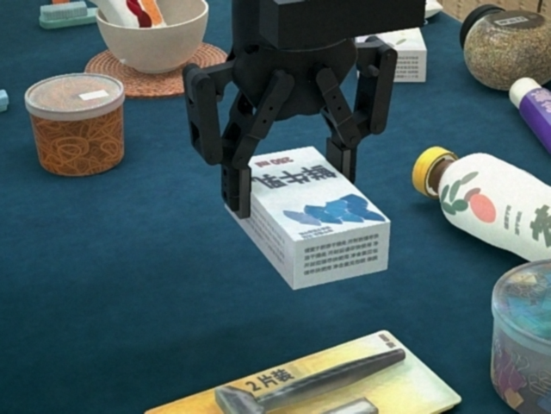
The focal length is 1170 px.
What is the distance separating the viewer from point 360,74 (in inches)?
29.99

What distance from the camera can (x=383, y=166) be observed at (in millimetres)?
1060

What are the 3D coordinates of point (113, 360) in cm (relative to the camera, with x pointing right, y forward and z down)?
(-11.2, 80.8, 10.6)

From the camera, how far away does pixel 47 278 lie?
0.91m

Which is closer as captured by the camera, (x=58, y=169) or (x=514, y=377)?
(x=514, y=377)

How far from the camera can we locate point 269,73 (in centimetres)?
70.8

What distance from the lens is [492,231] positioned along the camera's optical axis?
900mm

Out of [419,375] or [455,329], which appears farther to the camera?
[455,329]

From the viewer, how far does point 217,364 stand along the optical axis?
0.80m

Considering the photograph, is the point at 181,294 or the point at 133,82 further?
the point at 133,82

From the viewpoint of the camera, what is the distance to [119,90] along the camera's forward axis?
3.473 ft

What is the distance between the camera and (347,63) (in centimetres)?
72.8

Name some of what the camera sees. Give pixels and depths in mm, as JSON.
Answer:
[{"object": "white drink bottle", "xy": [497, 190], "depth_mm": 896}, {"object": "brown filled plastic jar", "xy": [89, 142], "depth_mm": 1038}]

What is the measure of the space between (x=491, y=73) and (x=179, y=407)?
57.6 cm

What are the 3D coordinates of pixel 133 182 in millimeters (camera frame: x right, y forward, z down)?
(-127, 1043, -22)

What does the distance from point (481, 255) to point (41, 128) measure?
15.88 inches

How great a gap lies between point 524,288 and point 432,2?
697mm

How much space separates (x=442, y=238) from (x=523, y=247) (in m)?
0.08
